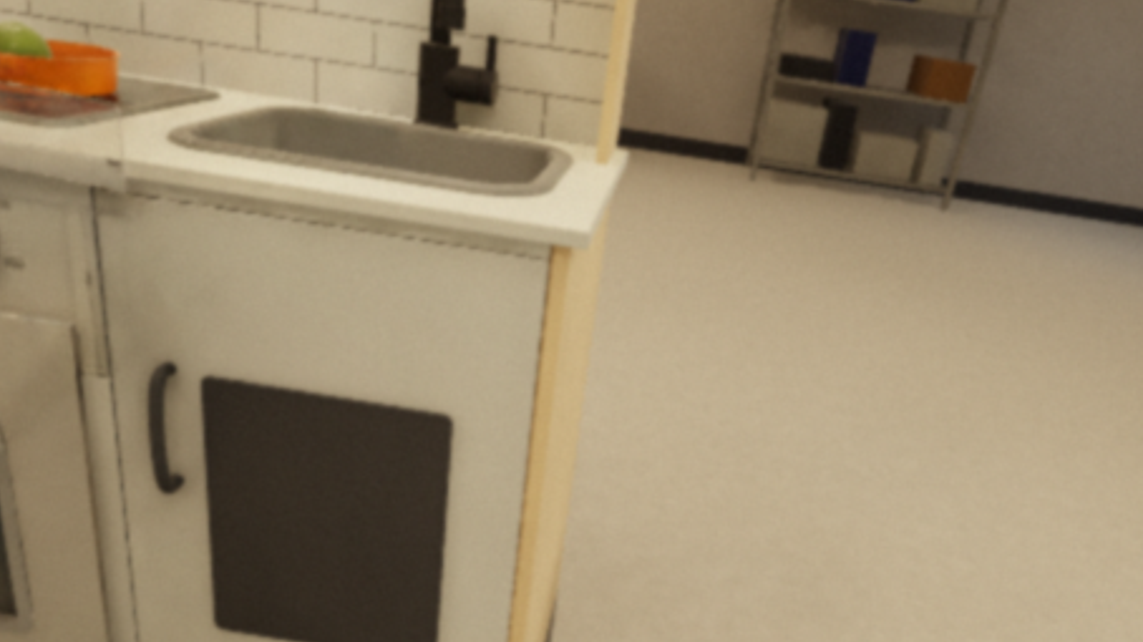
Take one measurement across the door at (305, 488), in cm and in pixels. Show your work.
True span ≈ 26.5 cm
Endpoints: (121, 468), (523, 512)
Span in pixels = √((523 − 121)² + (512 − 468)²) = 404 px
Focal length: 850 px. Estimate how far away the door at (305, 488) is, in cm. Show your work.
Distance from the camera = focal length × true span / span in pixels = 850 × 26.5 / 404 = 55.8 cm
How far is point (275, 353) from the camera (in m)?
0.511
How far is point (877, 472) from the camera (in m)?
1.680
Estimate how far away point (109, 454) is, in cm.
54.8
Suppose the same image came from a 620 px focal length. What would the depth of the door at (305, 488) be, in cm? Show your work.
Distance from the camera = focal length × true span / span in pixels = 620 × 26.5 / 404 = 40.7 cm
